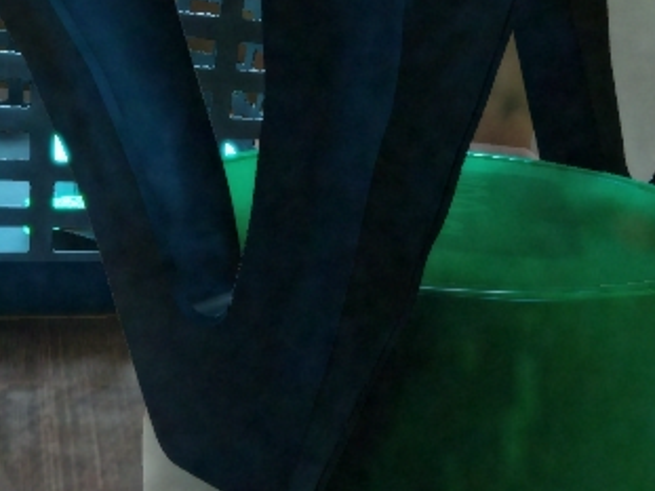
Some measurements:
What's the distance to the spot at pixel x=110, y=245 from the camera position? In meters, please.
It's 0.068 meters away.
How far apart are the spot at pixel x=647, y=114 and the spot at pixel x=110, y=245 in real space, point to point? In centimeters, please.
Approximately 67.5 centimeters.
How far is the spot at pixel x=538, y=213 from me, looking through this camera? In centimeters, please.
It's 9.1 centimeters away.
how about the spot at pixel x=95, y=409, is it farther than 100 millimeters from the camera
Yes
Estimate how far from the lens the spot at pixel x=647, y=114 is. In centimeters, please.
I'd say 67.2 centimeters.
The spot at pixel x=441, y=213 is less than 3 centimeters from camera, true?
No
